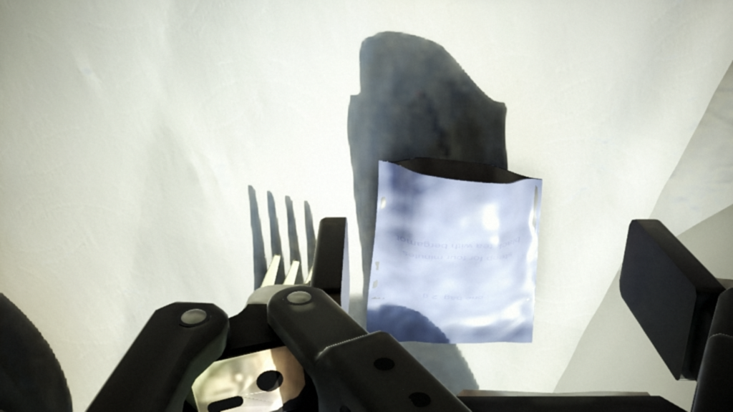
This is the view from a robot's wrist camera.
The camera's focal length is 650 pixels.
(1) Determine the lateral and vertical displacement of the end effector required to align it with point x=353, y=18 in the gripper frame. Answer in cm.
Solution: 3.4 cm left; 5.2 cm up.
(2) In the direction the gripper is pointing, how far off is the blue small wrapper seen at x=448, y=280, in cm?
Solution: 2.8 cm.
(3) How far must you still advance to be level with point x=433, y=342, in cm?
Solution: 3.8 cm.
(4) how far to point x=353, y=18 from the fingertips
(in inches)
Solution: 2.9 in.
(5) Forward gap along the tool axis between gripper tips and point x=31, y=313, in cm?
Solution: 4.1 cm.
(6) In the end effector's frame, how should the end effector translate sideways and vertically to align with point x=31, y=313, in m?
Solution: 0.149 m left; 0.049 m down.
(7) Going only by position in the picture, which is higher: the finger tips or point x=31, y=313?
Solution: The finger tips.
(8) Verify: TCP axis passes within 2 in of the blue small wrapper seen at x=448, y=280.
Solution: Yep.
